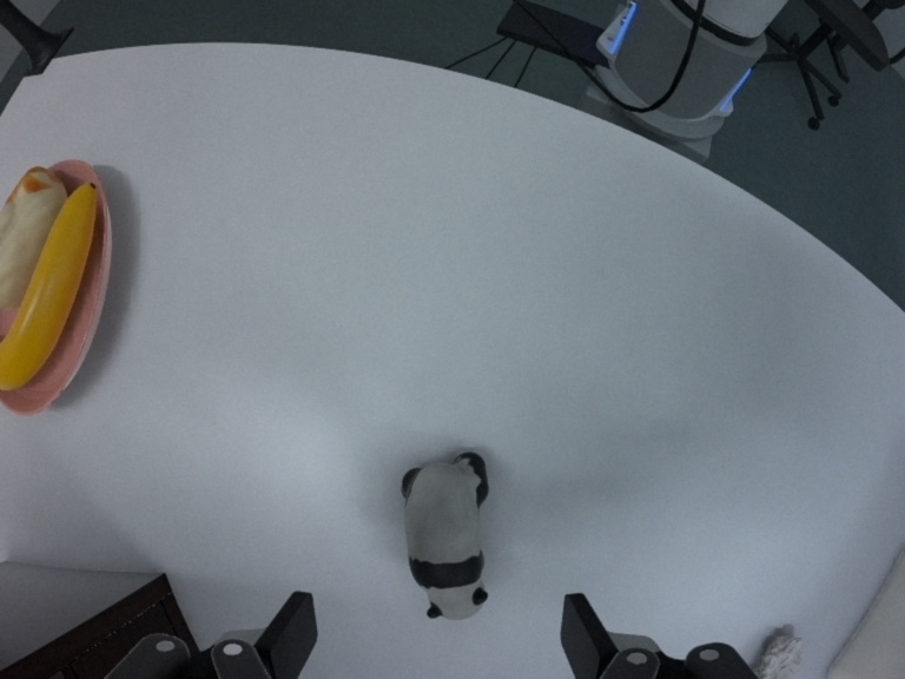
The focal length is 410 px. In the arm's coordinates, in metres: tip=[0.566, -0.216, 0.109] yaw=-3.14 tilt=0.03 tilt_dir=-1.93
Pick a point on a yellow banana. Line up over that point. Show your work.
Yellow banana: at (32, 337)
Spot straight below the gripper: (439, 568)
Offset right in the image ≈ -0.278 m
Offset up in the image ≈ 0.100 m
Image right, in the arm's axes = (cos(yaw), sin(yaw)) = (cos(-3.14), sin(-3.14)) = (-1.000, -0.002)
Image up, in the arm's axes = (-sin(yaw), cos(yaw)) = (0.002, -1.000)
Move = offset right × image right + offset up × image up = -0.278 × (-1.000, -0.002) + 0.100 × (0.002, -1.000) = (0.278, -0.099) m
Target = tip + move = (0.566, -0.216) + (0.278, -0.099) = (0.844, -0.315) m
Distance to move = √(0.278² + (-0.099)²) = 0.295 m
Lined up before moving (within 0.02 m)? 0.295 ≥ 0.02, so no
